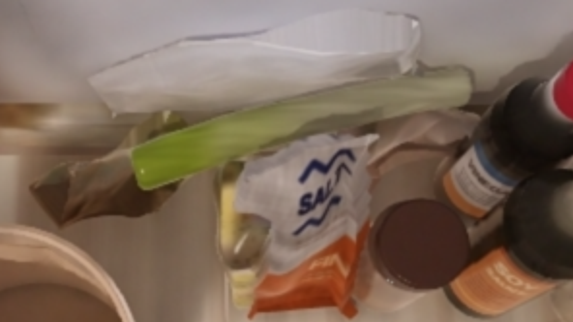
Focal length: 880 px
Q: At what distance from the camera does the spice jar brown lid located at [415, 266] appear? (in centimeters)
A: Approx. 53.9 cm.
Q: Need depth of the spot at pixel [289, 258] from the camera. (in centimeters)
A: Approx. 54.4 cm.
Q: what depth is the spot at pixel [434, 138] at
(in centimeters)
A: Approx. 62.4 cm.
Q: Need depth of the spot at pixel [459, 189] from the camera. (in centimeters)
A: Approx. 62.7 cm.
